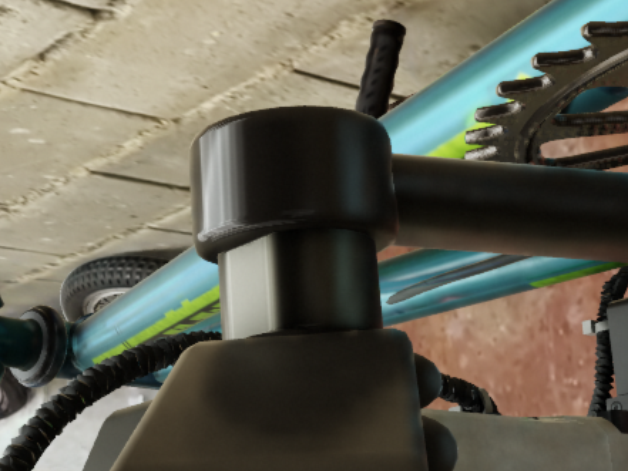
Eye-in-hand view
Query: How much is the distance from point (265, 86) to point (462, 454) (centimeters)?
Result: Around 86.6 cm.
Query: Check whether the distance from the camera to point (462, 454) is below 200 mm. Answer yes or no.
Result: No.
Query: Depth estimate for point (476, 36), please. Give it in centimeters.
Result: Around 115.0 cm.
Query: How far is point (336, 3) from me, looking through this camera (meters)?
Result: Around 1.075 m.
